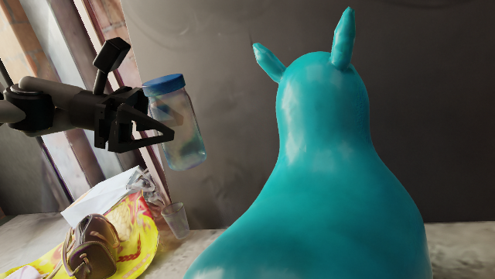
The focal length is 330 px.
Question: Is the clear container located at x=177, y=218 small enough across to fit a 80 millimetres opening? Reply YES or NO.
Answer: YES

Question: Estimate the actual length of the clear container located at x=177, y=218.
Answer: Probably 103 millimetres.

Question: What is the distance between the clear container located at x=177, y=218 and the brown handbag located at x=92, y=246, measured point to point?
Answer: It comes to 220 millimetres.

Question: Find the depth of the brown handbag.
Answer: The depth is 840 millimetres.

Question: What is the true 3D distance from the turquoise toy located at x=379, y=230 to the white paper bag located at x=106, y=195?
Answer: Around 970 millimetres.

